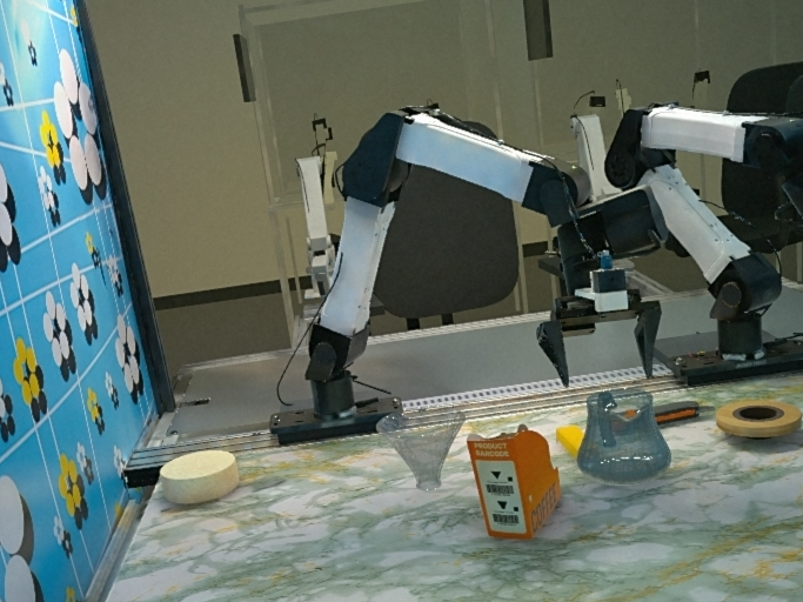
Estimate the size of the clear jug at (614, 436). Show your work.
True size: about 9.1 cm
Opposite edges: (583, 436), (663, 436)
Apparent size = 663 - 583 = 80 px
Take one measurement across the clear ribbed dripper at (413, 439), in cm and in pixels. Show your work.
True size: about 9.3 cm
Opposite edges: (376, 426), (447, 452)
Apparent size = sqrt((447 - 376)^2 + (452 - 426)^2) = 76 px
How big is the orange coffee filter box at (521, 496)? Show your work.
True size: about 11.5 cm
Opposite edges: (508, 437), (531, 539)
Apparent size = sqrt((531 - 508)^2 + (539 - 437)^2) = 105 px
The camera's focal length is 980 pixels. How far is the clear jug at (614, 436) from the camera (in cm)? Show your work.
Distance from the camera = focal length * true size / apparent size = 980 * 9.1 / 80 = 111.5 cm
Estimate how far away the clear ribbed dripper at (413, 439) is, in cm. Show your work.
Distance from the camera = focal length * true size / apparent size = 980 * 9.3 / 76 = 119.9 cm
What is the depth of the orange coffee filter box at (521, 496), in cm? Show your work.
Distance from the camera = focal length * true size / apparent size = 980 * 11.5 / 105 = 107.3 cm
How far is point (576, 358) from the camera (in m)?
1.655
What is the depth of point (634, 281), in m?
2.192
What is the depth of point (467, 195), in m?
2.926
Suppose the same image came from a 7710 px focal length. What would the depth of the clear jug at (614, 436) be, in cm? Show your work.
Distance from the camera = focal length * true size / apparent size = 7710 * 9.1 / 80 = 877.0 cm
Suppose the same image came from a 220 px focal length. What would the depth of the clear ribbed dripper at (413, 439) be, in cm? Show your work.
Distance from the camera = focal length * true size / apparent size = 220 * 9.3 / 76 = 26.9 cm
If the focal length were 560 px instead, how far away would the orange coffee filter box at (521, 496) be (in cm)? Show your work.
Distance from the camera = focal length * true size / apparent size = 560 * 11.5 / 105 = 61.3 cm
